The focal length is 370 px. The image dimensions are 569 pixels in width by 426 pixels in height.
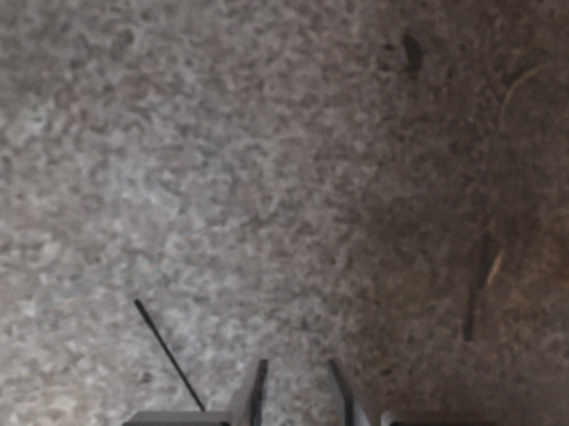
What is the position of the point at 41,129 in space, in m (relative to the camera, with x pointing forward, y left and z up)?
(0.229, 0.150, 0.051)

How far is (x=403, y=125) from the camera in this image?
266 mm

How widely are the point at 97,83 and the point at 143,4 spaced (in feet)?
0.190

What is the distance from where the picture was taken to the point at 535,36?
0.922 feet

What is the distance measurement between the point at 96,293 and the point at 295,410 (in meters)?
0.156

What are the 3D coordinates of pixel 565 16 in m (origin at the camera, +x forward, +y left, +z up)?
(0.285, -0.216, 0.151)

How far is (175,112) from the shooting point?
0.241 metres

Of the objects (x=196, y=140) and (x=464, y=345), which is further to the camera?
(x=464, y=345)

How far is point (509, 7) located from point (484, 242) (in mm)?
178

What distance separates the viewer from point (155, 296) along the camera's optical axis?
0.242 meters

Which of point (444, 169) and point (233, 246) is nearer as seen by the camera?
point (233, 246)

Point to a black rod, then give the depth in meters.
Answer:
(139,306), 0.238 meters

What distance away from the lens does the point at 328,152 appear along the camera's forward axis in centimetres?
25.8

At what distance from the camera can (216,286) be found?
24.8 cm

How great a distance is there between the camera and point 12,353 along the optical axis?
0.753 feet

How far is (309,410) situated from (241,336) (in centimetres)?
7.3

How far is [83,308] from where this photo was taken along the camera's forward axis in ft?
0.772
